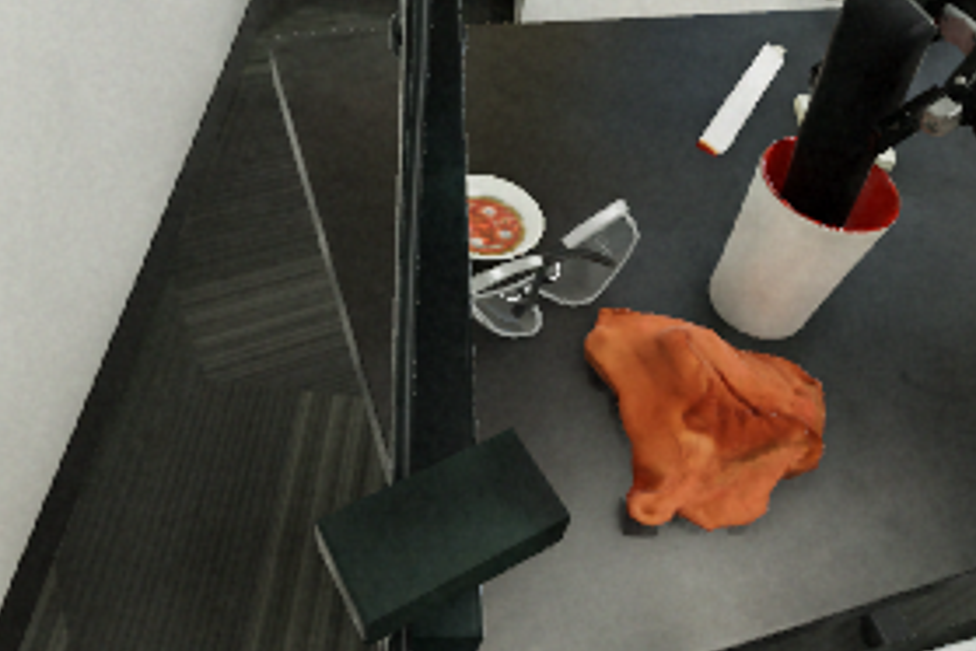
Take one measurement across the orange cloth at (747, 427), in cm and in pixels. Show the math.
True size ≈ 12.5 cm
Opposite edges: (619, 414), (821, 436)
Size in pixels = √((821 - 619)² + (436 - 414)²) = 203 px
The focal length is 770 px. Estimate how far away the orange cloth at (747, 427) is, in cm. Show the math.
Distance from the camera = focal length × true size / size in pixels = 770 × 12.5 / 203 = 47.4 cm
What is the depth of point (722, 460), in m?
0.469
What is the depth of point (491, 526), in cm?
14.5
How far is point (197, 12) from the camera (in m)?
1.586
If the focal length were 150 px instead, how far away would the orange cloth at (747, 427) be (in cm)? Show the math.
Distance from the camera = focal length × true size / size in pixels = 150 × 12.5 / 203 = 9.2 cm
